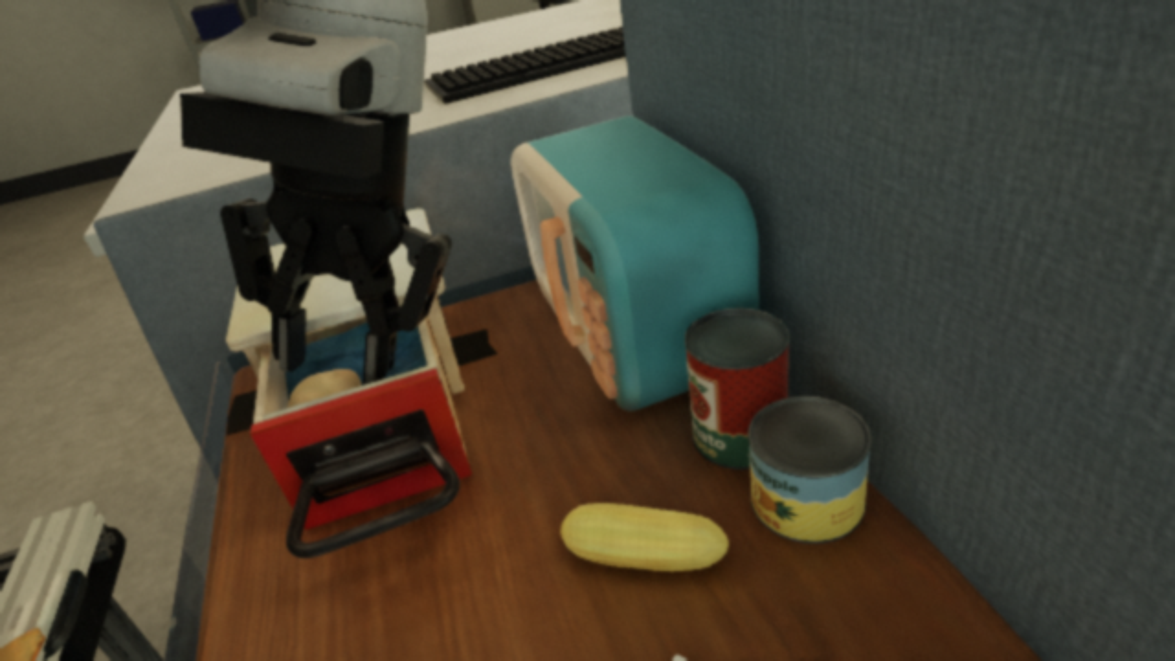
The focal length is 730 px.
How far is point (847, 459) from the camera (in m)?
0.381
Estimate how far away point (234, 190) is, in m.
0.628
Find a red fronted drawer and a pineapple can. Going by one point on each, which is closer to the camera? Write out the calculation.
Red fronted drawer: at (402, 439), depth ≈ 45.0 cm
Pineapple can: at (797, 467), depth ≈ 38.2 cm
Compare the depths: 38.2 < 45.0
Answer: pineapple can
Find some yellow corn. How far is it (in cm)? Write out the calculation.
Location: (612, 526)
Edge pixels: (561, 529), (728, 546)
Size in pixels = sqrt((728 - 561)^2 + (546 - 529)^2) = 168 px
Actual size ≈ 9.1 cm
Depth = focal length * actual size / size in pixels = 730 * 9.1 / 168 = 39.5 cm
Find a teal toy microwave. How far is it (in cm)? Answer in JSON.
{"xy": [606, 202], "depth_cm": 45.8}
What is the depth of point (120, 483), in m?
1.587
